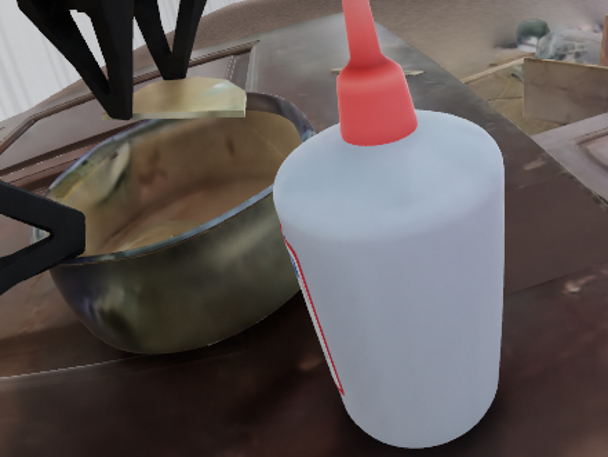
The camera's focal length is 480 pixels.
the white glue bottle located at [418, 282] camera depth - 9cm
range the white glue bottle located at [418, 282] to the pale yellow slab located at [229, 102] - 13cm
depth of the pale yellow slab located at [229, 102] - 20cm
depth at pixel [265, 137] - 29cm
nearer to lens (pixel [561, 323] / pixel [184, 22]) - Pixel [561, 323]
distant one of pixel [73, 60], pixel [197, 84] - Pixel [197, 84]
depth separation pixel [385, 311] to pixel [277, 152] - 19cm
